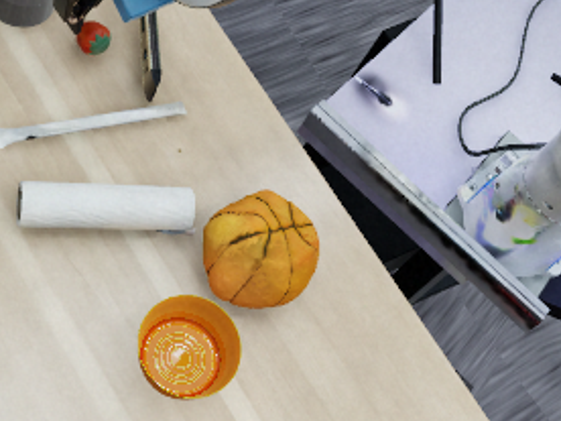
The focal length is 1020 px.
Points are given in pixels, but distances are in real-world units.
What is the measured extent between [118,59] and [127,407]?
1.515 feet

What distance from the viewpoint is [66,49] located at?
4.312 ft

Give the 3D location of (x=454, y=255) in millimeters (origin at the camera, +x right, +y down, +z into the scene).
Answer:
(243, 62, 1439)

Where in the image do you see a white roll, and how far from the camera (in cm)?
(165, 208), 120.5 cm

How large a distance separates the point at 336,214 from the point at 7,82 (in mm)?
455

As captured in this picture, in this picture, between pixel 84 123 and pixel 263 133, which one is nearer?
pixel 84 123

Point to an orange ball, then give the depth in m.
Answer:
(271, 238), 1.171 m

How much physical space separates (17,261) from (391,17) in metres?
1.90

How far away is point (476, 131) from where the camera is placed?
1.60 metres

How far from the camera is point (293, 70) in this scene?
2.67 m

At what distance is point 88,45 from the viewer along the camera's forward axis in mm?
1291

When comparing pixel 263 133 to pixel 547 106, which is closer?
pixel 263 133

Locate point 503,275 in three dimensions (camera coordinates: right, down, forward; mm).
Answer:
(308, 89, 1428)

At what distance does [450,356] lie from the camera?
2433 mm

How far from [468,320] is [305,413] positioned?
1.35m

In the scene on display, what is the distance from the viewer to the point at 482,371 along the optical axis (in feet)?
8.02

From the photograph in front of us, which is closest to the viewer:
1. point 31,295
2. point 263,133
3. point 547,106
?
point 31,295

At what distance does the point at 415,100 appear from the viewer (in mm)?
1583

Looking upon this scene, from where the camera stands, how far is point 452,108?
1.60 m
